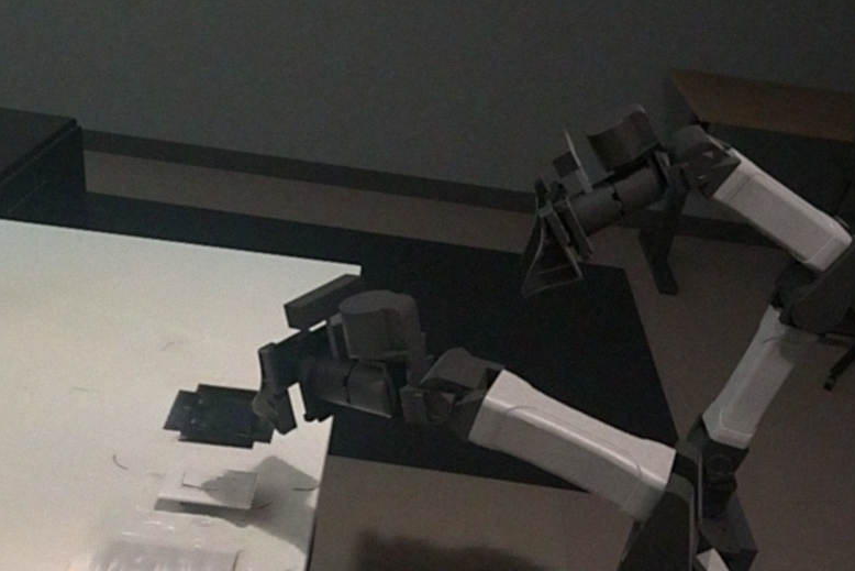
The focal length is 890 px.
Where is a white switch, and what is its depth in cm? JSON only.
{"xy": [240, 496], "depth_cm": 107.8}
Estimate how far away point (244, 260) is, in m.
1.682
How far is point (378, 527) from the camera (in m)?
2.239
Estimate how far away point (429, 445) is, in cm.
254.6
